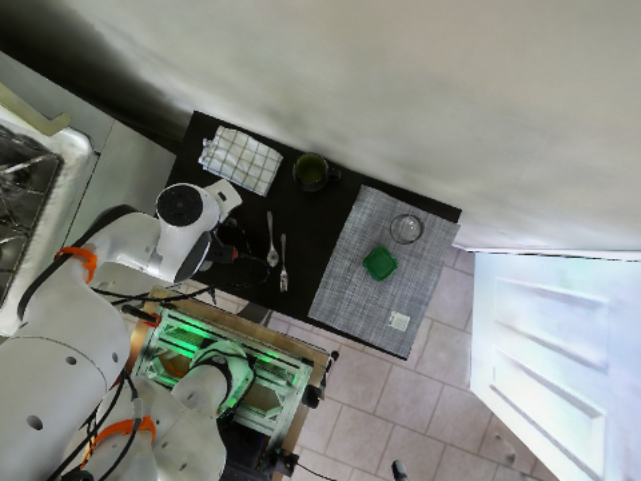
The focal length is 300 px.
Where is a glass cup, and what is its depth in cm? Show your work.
Location: (409, 233)
Endpoints: (390, 229), (424, 229)
Apparent size = 424 - 390 = 34 px
Real size: about 10.0 cm
Distance from the camera = focal length * real size / apparent size = 300 * 10.0 / 34 = 88.2 cm
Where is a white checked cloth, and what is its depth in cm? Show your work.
Location: (233, 147)
Endpoints: (203, 141), (275, 174)
Apparent size = sqrt((275 - 203)^2 + (174 - 141)^2) = 79 px
Real size: about 25.2 cm
Distance from the camera = focal length * real size / apparent size = 300 * 25.2 / 79 = 95.7 cm
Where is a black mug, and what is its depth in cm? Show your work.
Location: (311, 175)
Endpoints: (296, 160), (325, 183)
Apparent size = sqrt((325 - 296)^2 + (183 - 160)^2) = 37 px
Real size: about 11.3 cm
Distance from the camera = focal length * real size / apparent size = 300 * 11.3 / 37 = 91.6 cm
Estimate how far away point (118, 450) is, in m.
0.429
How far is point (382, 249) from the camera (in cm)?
89.8
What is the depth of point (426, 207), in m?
0.933
